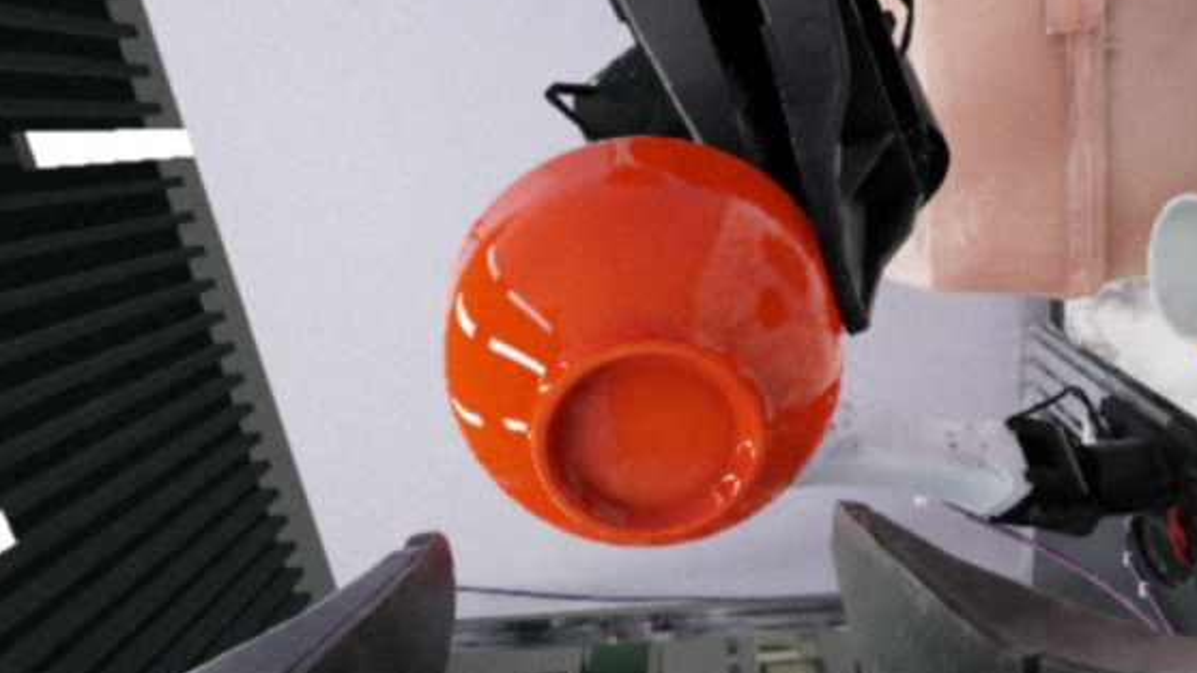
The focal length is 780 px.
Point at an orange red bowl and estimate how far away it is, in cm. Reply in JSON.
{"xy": [585, 373], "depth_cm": 16.2}
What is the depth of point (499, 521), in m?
1.03
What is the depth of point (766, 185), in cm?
19.8
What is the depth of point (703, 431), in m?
0.18
